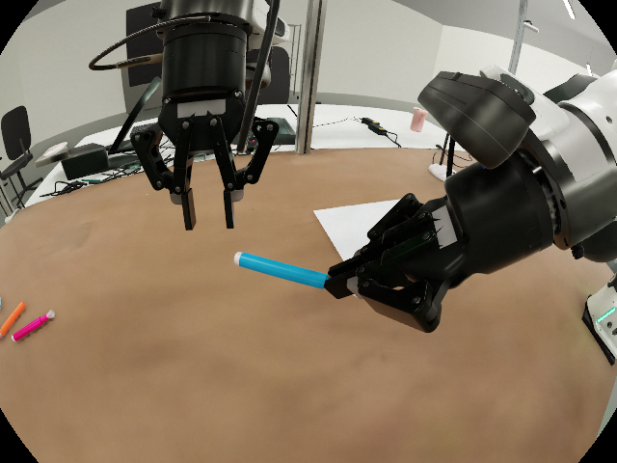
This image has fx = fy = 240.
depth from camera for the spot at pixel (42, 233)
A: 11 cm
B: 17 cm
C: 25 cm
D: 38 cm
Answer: D
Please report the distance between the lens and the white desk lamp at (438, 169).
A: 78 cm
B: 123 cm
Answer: A
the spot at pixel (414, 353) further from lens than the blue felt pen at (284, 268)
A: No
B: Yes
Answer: B
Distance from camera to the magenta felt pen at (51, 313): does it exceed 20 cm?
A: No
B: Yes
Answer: B
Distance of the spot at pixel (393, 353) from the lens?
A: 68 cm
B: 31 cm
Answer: B
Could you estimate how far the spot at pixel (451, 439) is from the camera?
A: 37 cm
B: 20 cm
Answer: B
